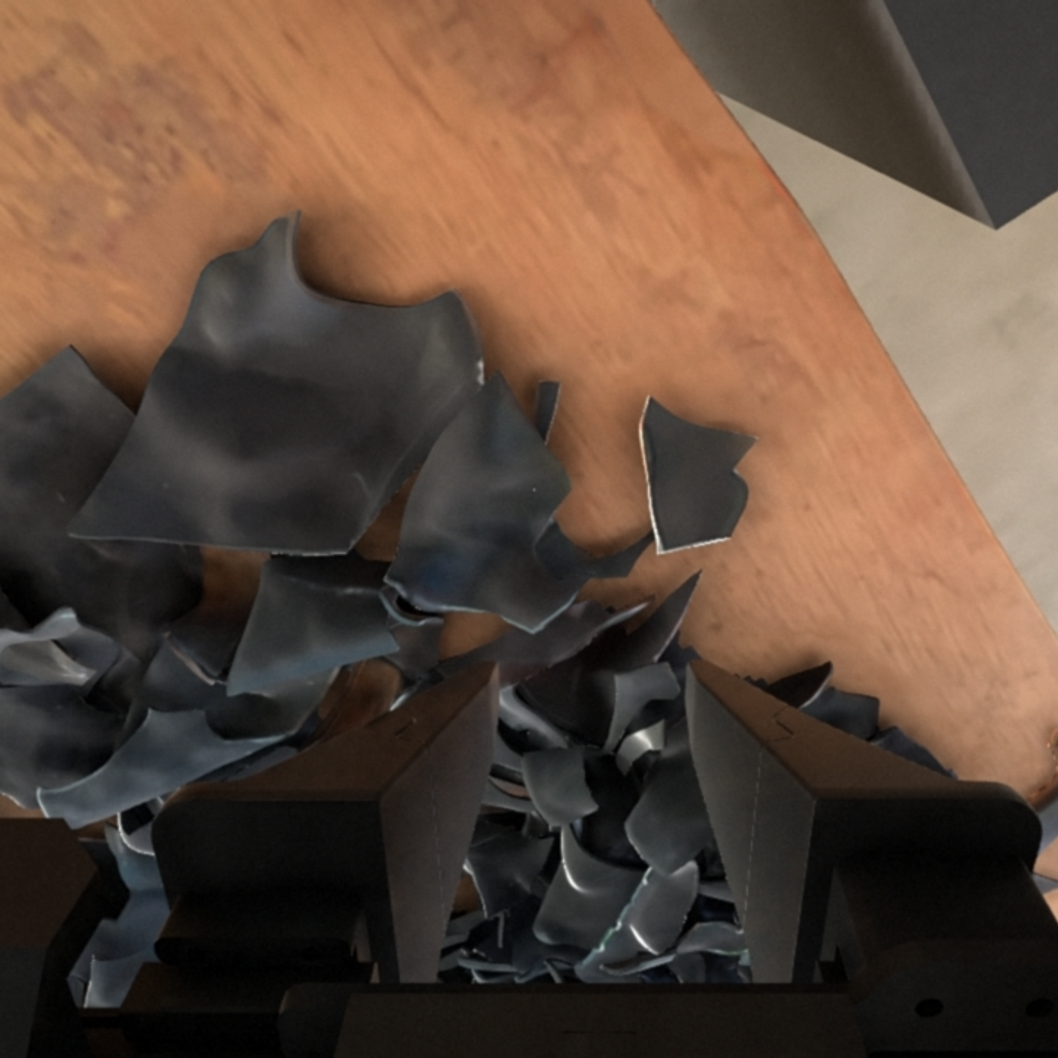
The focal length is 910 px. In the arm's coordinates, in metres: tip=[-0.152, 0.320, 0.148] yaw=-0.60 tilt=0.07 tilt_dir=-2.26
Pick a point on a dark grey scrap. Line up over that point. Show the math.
Dark grey scrap: at (703, 504)
Where the gripper would land: (592, 483)
Offset right in the image ~ 0.031 m
Offset up in the image ~ 0.001 m
Image right, in the arm's axes = (cos(yaw), sin(yaw)) = (cos(-0.60), sin(-0.60)) = (0.825, -0.565)
Image up, in the arm's axes = (-sin(yaw), cos(yaw)) = (0.565, 0.825)
Move = offset right * image right + offset up * image up = 0.031 * (0.825, -0.565) + 0.001 * (0.565, 0.825) = (0.026, -0.017) m
Goal = tip + move = (-0.152, 0.320) + (0.026, -0.017) = (-0.126, 0.303) m
Length of the move = sqrt(0.026**2 + (-0.017)**2) = 0.031 m
Lined up before moving (within 0.02 m)? 0.031 >= 0.02, so no
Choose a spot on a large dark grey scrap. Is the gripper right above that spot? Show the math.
Large dark grey scrap: at (275, 381)
Where the gripper would land: (592, 483)
Offset right in the image ~ -0.086 m
Offset up in the image ~ 0.032 m
Image right, in the arm's axes = (cos(yaw), sin(yaw)) = (cos(-0.60), sin(-0.60)) = (0.825, -0.565)
Image up, in the arm's axes = (-sin(yaw), cos(yaw)) = (0.565, 0.825)
Move = offset right * image right + offset up * image up = -0.086 * (0.825, -0.565) + 0.032 * (0.565, 0.825) = (-0.053, 0.075) m
Goal = tip + move = (-0.152, 0.320) + (-0.053, 0.075) = (-0.205, 0.395) m
Length of the move = sqrt((-0.053)**2 + 0.075**2) = 0.092 m
Lined up (within 0.02 m)? 0.092 >= 0.02, so no
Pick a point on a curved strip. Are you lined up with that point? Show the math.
Curved strip: at (1051, 813)
Where the gripper would land: (592, 483)
Offset right in the image ~ 0.163 m
Offset up in the image ~ -0.127 m
Image right, in the arm's axes = (cos(yaw), sin(yaw)) = (cos(-0.60), sin(-0.60)) = (0.825, -0.565)
Image up, in the arm's axes = (-sin(yaw), cos(yaw)) = (0.565, 0.825)
Move = offset right * image right + offset up * image up = 0.163 * (0.825, -0.565) + (-0.127) * (0.565, 0.825) = (0.063, -0.197) m
Goal = tip + move = (-0.152, 0.320) + (0.063, -0.197) = (-0.089, 0.123) m
Length of the move = sqrt(0.063**2 + (-0.197)**2) = 0.207 m
Lined up (within 0.02 m)? 0.207 >= 0.02, so no
